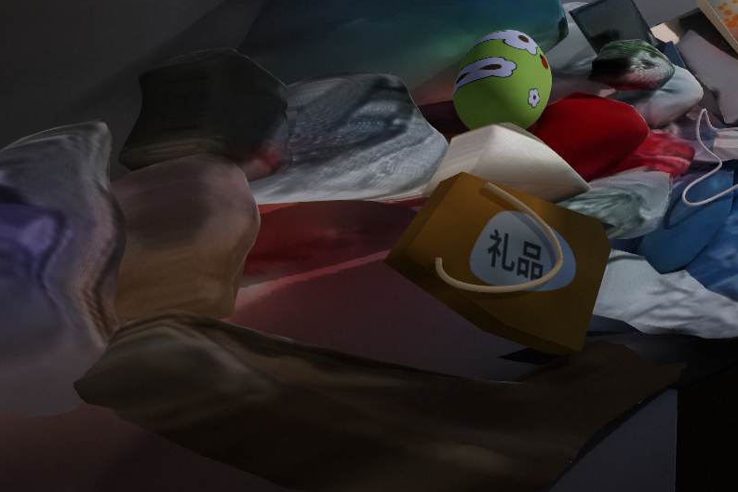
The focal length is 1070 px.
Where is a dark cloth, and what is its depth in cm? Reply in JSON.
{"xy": [149, 367], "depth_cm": 90.5}
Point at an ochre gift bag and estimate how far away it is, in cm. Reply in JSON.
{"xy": [503, 256], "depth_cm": 104.8}
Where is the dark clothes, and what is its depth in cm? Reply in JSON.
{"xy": [187, 113], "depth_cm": 114.2}
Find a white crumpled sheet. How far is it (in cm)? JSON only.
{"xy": [716, 316], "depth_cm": 108.3}
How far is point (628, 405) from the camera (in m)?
1.027
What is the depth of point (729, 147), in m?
1.199
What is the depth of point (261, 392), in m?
0.906
